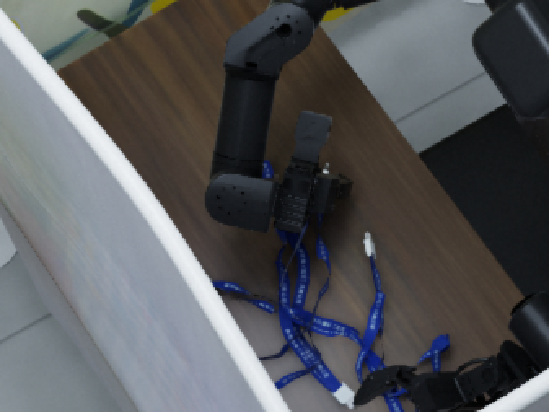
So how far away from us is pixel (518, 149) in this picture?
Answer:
3.56 metres
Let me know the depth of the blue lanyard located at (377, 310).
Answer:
3.01 metres
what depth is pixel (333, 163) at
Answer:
3.11 metres
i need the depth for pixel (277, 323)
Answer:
3.02 metres
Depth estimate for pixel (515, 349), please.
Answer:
2.71 metres
